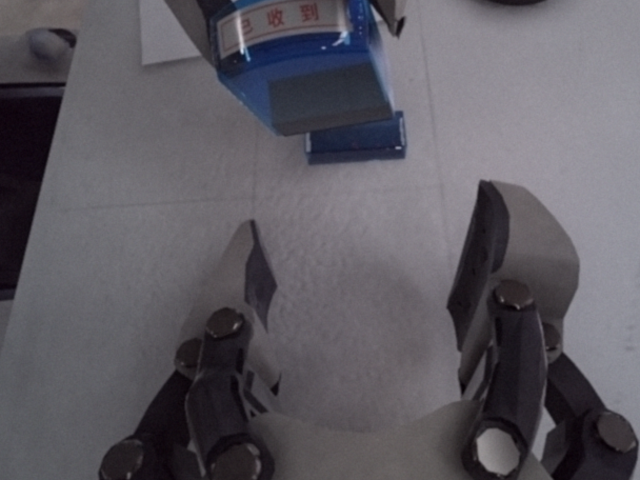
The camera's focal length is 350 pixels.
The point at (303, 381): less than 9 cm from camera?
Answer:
no
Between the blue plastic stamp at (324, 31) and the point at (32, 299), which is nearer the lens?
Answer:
the blue plastic stamp at (324, 31)
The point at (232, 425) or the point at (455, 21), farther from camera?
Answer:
the point at (455, 21)
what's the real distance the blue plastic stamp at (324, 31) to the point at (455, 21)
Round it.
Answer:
15 cm
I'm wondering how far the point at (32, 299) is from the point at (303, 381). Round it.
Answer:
13 cm
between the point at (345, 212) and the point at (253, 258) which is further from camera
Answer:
the point at (345, 212)
